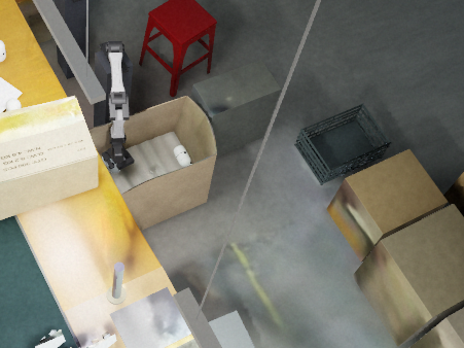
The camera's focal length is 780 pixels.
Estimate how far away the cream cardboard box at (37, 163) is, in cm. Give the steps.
True size ≈ 42.5 cm
Edge pixels: (19, 109), (51, 202)
Size in pixels = √((51 - 19)² + (202 - 109)²) = 98 px
Depth = focal length · true size / size in pixels = 780 · 42.5 / 98 = 338.3 cm
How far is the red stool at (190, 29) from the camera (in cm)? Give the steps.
True size ≈ 40.9 cm
Edge pixels: (159, 62), (208, 12)
Size in pixels = √((208 - 159)² + (62 - 12)²) = 70 px
Depth = focal length · true size / size in pixels = 780 · 40.9 / 70 = 455.7 cm
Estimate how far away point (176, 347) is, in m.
3.155
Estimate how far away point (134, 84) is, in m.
4.630
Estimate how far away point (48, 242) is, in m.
3.331
